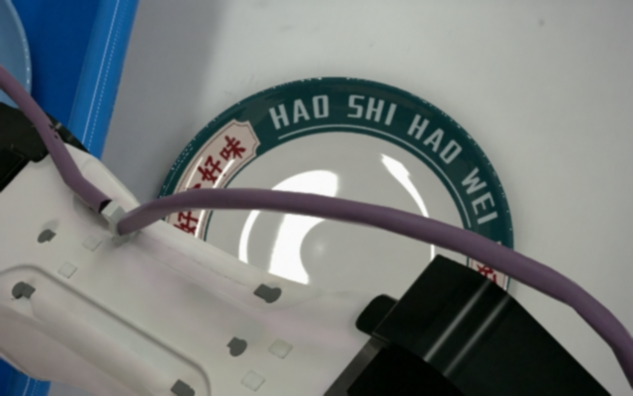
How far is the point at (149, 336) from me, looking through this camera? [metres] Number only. 0.455
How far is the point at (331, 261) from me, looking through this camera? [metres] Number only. 0.840
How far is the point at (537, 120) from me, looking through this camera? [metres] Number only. 0.869
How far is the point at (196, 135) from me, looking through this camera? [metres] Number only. 0.854
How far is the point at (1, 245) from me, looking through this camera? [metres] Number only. 0.519
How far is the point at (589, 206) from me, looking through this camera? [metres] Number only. 0.849
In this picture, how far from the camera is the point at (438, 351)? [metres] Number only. 0.396
